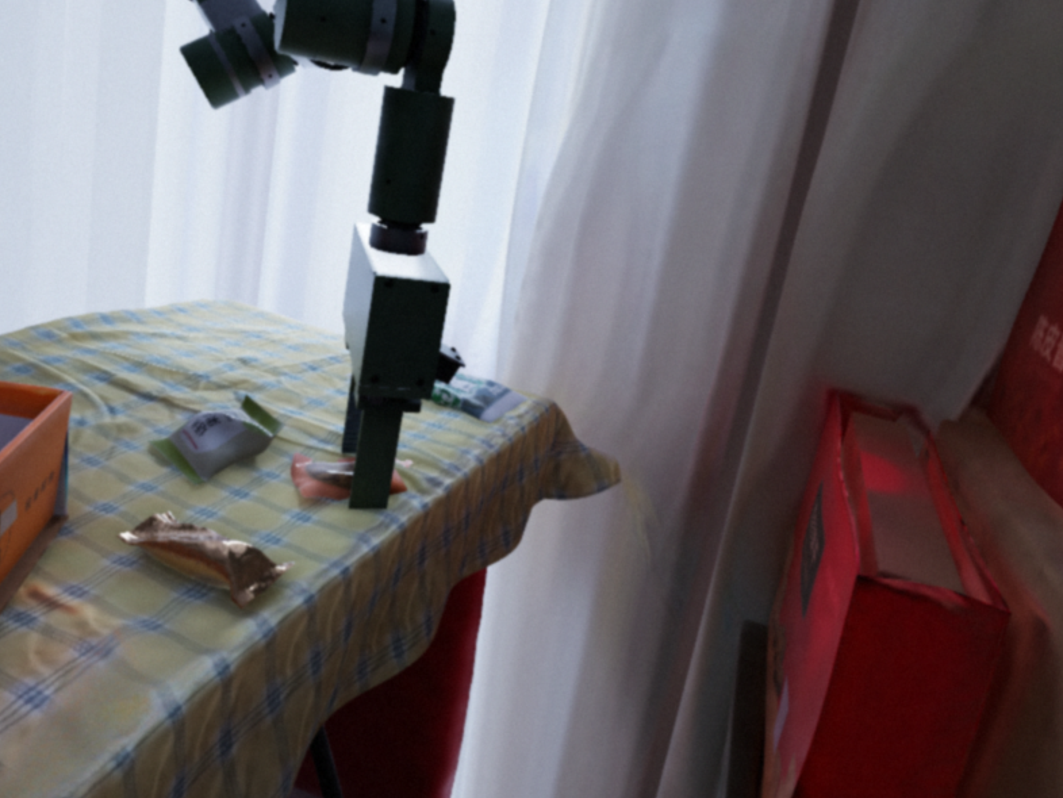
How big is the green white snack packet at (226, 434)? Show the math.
Physical span ≈ 7.3 cm
Endpoints: (171, 463), (269, 413)
Span in pixels = √((269 - 171)² + (463 - 413)²) = 110 px
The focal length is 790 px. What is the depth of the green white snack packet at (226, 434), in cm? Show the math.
Distance = focal length × physical span / span in pixels = 790 × 7.3 / 110 = 52.4 cm
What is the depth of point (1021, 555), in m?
0.436
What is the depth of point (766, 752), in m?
0.590
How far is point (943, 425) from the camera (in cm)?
62.1
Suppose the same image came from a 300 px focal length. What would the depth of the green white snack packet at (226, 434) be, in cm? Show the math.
Distance = focal length × physical span / span in pixels = 300 × 7.3 / 110 = 19.9 cm
